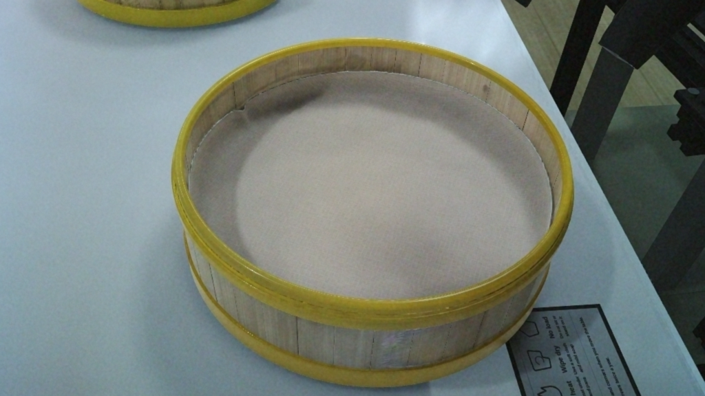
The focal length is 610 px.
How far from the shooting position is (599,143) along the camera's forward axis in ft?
3.449

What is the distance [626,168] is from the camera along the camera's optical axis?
1067 millimetres

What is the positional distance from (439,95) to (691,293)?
67.5 centimetres

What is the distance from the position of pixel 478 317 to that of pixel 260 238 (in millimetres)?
122

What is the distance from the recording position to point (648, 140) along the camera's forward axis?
1.125m

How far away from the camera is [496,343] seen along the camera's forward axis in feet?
1.010

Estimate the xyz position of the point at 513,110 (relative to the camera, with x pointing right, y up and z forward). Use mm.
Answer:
(98, 54, 375)

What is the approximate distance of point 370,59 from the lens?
0.408m

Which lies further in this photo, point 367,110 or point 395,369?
point 367,110

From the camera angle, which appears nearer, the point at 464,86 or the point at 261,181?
the point at 261,181

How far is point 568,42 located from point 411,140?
790 millimetres

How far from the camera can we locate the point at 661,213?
0.995 m

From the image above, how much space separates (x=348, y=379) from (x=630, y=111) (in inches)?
42.06

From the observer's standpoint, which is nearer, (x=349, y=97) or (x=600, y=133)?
(x=349, y=97)

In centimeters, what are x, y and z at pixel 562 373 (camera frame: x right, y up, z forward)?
(10.6, -8.9, 31.0)

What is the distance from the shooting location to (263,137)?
38.7 centimetres

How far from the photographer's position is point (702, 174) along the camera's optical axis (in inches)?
29.71
